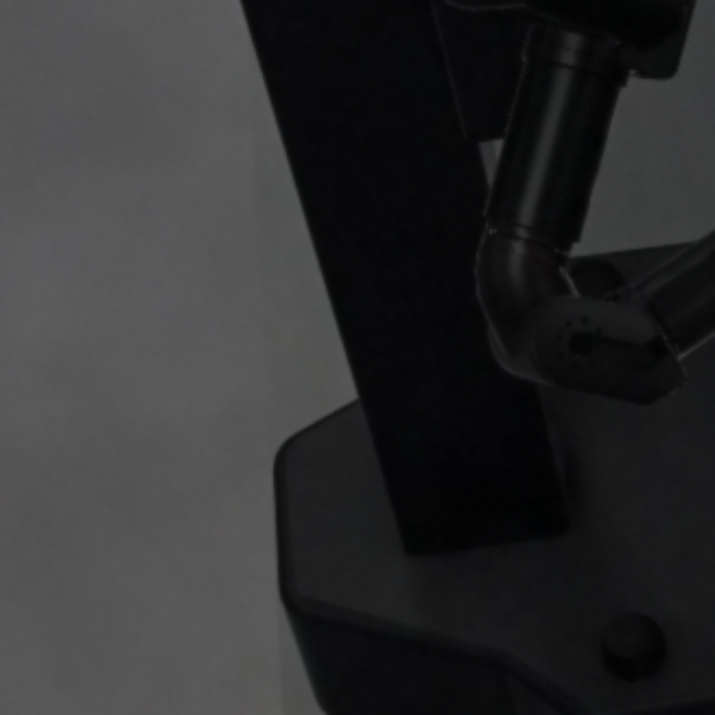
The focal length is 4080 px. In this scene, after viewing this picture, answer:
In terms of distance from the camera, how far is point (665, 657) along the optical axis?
418.8cm

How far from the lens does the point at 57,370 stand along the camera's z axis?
498.0cm

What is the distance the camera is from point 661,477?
170.54 inches

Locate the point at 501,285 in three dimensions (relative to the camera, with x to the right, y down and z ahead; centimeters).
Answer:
(12.0, -6.0, 339.4)

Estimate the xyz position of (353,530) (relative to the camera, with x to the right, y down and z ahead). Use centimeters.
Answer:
(-0.5, 18.5, 436.2)

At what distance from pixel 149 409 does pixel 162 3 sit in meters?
0.665

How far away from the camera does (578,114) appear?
3.385 meters

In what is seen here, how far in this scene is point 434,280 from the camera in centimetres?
396.3

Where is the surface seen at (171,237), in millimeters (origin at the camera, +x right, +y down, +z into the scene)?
(-231, -149, 5081)

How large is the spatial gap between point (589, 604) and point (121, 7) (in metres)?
1.411

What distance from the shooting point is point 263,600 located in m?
4.720

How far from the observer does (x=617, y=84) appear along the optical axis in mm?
3402

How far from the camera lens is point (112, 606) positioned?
15.583ft

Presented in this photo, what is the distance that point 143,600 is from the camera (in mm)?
4748
